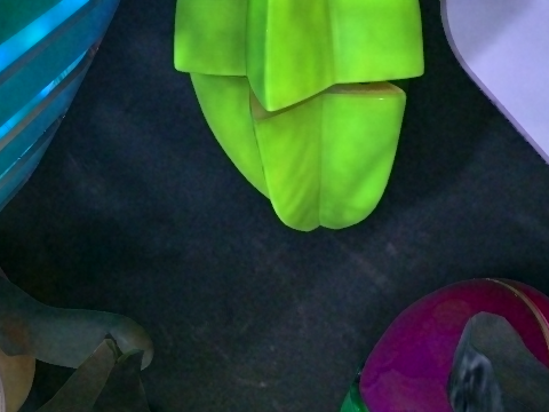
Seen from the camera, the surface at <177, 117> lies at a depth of 21.3 centimeters.
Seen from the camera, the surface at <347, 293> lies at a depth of 21.1 centimeters.
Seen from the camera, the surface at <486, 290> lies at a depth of 16.1 centimeters.
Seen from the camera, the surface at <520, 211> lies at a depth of 17.0 centimeters.
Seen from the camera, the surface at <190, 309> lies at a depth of 25.3 centimeters.
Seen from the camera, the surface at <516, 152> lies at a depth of 16.4 centimeters.
